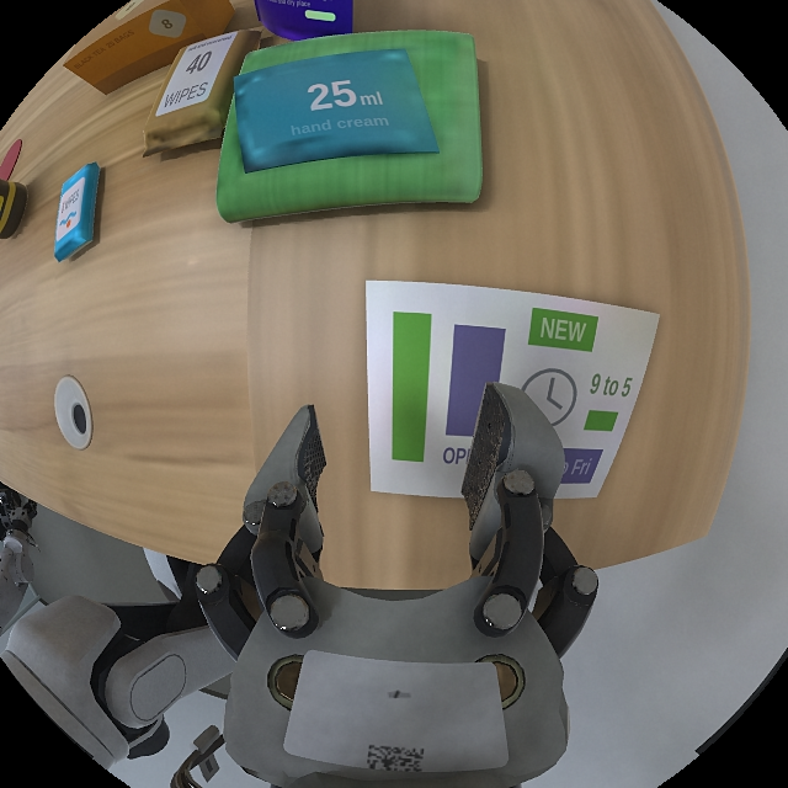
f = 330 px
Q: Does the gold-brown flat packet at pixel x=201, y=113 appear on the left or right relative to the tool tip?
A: My answer: left.
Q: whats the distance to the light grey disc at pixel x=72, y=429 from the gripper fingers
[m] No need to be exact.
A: Approximately 0.32 m.
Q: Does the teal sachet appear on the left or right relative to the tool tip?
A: Left.
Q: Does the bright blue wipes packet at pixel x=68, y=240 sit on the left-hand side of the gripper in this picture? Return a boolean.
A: True
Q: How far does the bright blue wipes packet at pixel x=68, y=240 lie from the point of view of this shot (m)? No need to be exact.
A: About 0.15 m.
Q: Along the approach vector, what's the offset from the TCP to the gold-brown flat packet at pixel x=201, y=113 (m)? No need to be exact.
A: Around 0.13 m forward.
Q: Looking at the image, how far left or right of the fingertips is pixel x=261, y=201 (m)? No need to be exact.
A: Should be 0.08 m left.
